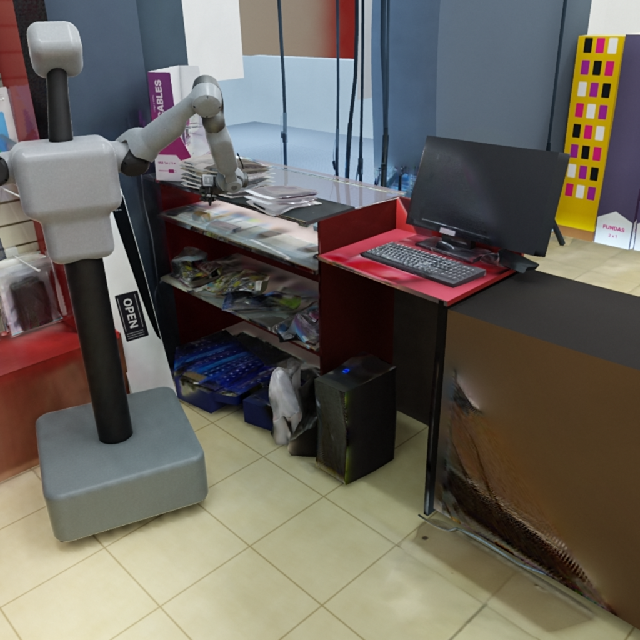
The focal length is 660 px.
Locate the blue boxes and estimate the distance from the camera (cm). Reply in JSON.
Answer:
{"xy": [192, 369], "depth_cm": 327.9}

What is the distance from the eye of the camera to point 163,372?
3.138 metres

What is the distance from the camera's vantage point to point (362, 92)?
3.921 meters

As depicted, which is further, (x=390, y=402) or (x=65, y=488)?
(x=390, y=402)

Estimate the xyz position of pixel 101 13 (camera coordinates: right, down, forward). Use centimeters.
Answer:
(-92.4, -129.7, 280.7)

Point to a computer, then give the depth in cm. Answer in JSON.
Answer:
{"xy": [350, 402], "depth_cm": 251.5}

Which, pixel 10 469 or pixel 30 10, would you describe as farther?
pixel 10 469

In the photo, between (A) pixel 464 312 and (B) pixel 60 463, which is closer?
(A) pixel 464 312

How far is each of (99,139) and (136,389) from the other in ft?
4.260

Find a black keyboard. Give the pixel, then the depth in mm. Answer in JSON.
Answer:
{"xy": [434, 270], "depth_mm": 2290}

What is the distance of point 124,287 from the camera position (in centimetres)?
298.0

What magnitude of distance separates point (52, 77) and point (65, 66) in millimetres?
52

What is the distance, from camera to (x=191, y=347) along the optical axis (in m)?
3.433

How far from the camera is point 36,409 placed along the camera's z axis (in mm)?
2757

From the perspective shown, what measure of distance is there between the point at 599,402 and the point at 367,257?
974 millimetres

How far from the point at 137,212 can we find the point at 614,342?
7.342 feet

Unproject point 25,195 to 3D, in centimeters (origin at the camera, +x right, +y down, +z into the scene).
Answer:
(-90.2, -38.3, 203.6)

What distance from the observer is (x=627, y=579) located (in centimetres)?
197.0

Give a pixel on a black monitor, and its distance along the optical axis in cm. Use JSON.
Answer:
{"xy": [451, 192], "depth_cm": 247.5}

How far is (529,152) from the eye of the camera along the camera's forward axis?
7.388 feet

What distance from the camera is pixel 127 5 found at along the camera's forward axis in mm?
2876
